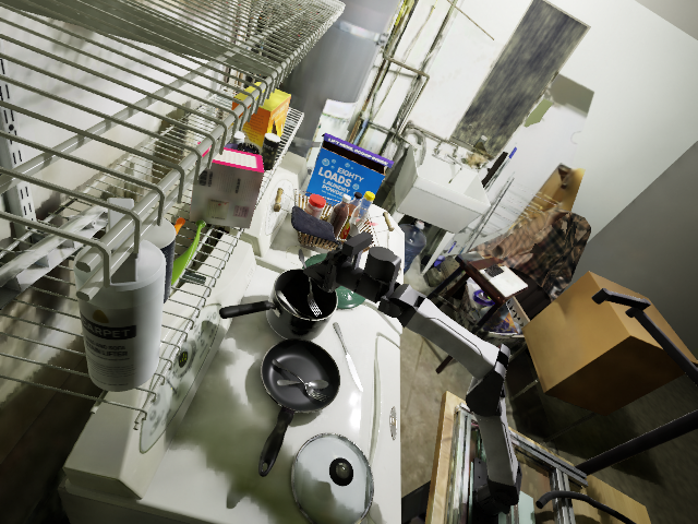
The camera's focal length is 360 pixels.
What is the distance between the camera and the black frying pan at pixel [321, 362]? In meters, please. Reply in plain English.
By my estimate, the black frying pan at pixel [321, 362] is 0.968 metres from the camera.
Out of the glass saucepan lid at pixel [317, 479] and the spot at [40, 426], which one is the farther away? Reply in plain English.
Depth comparison of the glass saucepan lid at pixel [317, 479] and the spot at [40, 426]: the farther is the spot at [40, 426].
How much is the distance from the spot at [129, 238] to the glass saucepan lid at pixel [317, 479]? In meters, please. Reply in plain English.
Measured point to point, the spot at [129, 238] and the glass saucepan lid at pixel [317, 479] are 0.727 metres apart.
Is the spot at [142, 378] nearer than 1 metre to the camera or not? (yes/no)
Yes.
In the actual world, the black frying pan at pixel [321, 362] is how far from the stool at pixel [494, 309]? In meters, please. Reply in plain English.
Measured point to point, the black frying pan at pixel [321, 362] and the stool at pixel [494, 309] are 1.435 metres apart.
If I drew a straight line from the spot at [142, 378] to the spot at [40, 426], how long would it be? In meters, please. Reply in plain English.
The segment joining the spot at [142, 378] and the spot at [40, 426] has a length of 0.768 metres.
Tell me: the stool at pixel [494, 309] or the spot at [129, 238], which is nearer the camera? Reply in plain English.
From the camera's viewpoint, the closer of the stool at pixel [494, 309] and the spot at [129, 238] is the spot at [129, 238].
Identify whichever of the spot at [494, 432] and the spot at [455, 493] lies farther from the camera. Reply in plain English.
Ranking the spot at [494, 432] and the spot at [455, 493] by depth, the farther comes out as the spot at [455, 493].
